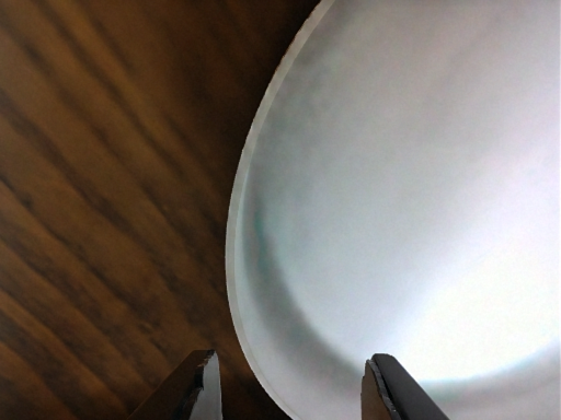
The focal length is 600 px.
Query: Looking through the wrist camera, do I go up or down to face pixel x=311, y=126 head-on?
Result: up
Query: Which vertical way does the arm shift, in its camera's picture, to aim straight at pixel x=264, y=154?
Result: up
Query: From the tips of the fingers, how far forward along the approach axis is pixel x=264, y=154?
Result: 0.064 meters
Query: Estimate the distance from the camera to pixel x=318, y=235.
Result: 0.164 meters
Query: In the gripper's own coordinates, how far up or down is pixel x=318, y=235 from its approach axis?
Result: 0.013 meters down
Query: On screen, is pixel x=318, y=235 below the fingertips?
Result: no
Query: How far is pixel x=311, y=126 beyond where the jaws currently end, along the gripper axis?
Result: 0.068 meters
